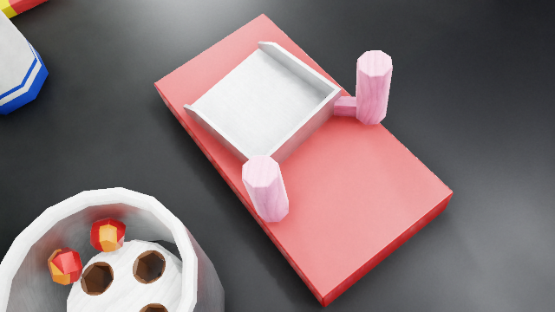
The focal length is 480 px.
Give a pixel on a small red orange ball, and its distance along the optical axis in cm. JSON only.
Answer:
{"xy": [65, 268], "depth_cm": 20.5}

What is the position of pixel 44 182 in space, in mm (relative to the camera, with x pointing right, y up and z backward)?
(-138, -16, -281)

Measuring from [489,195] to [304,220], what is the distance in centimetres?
9.8

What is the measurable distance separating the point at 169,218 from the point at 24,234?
62mm

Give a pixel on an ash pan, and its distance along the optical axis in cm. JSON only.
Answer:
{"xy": [289, 107], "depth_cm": 25.4}

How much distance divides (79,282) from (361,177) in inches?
5.50

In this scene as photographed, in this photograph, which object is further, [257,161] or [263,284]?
[263,284]

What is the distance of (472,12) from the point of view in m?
0.301

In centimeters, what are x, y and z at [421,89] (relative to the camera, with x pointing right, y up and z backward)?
(8.5, 3.9, -27.9)

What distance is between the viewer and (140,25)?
0.331m

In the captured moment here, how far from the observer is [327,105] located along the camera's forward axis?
0.784ft

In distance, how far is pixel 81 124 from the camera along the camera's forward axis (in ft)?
0.977

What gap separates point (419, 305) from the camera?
224 millimetres

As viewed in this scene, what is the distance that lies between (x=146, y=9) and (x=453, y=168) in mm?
232

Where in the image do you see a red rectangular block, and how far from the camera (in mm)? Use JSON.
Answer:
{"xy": [353, 179], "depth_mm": 233}

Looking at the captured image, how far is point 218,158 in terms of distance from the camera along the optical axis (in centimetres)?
24.8

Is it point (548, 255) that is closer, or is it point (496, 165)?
point (548, 255)

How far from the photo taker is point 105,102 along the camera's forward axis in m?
0.303

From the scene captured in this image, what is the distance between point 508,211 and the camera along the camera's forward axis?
0.239 meters

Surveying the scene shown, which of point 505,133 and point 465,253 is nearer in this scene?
point 465,253
